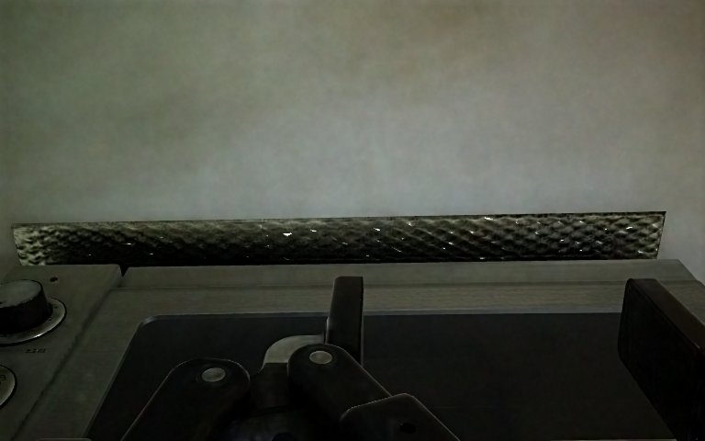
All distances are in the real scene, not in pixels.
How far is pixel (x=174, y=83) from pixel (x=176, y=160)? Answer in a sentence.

Taking depth into account, pixel (x=174, y=83) and pixel (x=176, y=160) are 4.9 cm apart.

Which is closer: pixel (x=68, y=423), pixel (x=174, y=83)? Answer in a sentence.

Comparing pixel (x=68, y=423) and pixel (x=174, y=83), the smaller distance from the camera belongs to pixel (x=68, y=423).

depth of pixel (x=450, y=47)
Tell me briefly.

The range from the camera to pixel (x=450, y=47) is 38.9 cm.

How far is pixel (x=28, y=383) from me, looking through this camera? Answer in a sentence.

Seen from the camera, pixel (x=28, y=383) lies at a depth of 31.0 cm.

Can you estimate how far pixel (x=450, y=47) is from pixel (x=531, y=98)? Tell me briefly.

The straight-line distance between pixel (x=531, y=98) and pixel (x=450, y=47) is 6.0 cm.

